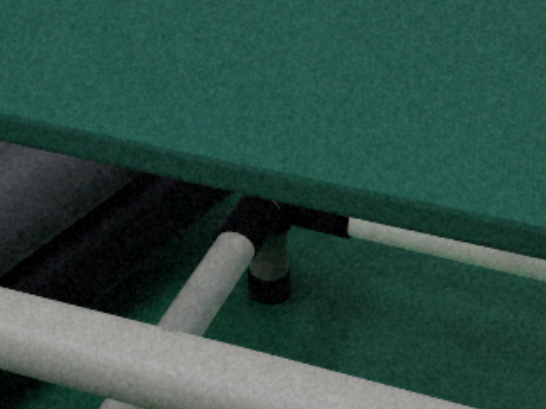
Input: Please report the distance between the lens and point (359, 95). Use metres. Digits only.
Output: 0.541
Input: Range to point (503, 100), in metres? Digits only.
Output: 0.535
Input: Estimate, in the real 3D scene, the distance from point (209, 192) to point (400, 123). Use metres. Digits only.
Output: 0.579
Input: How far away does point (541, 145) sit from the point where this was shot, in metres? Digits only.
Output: 0.509
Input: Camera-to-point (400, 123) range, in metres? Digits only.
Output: 0.523
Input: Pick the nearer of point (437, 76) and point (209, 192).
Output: point (437, 76)
